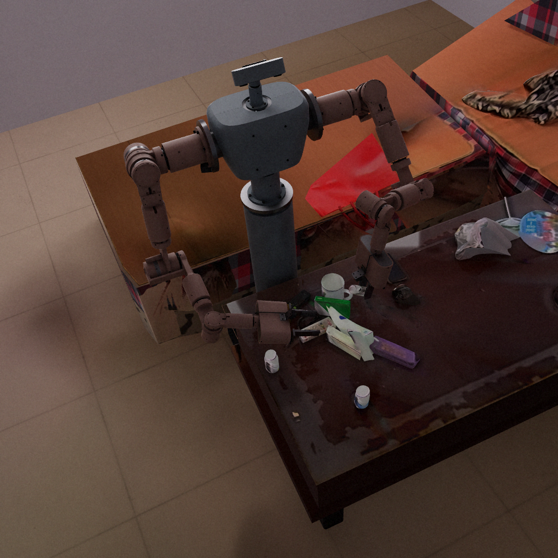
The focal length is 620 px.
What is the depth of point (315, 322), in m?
2.178
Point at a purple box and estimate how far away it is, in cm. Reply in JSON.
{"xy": [382, 351], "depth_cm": 208.1}
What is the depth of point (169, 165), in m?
1.902
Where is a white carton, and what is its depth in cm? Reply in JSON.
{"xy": [340, 341], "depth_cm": 210.1}
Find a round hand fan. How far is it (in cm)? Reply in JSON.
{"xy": [536, 233], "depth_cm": 241.8}
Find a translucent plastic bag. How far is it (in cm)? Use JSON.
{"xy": [481, 241], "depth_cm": 229.2}
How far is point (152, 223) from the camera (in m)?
1.932
